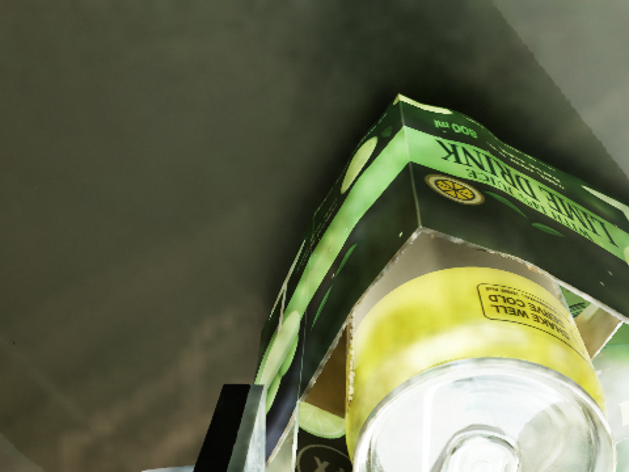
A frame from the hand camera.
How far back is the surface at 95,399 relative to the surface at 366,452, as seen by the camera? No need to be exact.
It's 18 centimetres deeper.
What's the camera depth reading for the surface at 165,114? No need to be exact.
That's 30 centimetres.
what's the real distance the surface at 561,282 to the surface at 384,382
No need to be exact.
~5 centimetres
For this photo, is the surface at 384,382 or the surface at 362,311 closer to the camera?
Looks like the surface at 384,382.
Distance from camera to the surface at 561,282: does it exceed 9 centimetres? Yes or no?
yes
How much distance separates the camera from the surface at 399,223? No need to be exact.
21 centimetres.
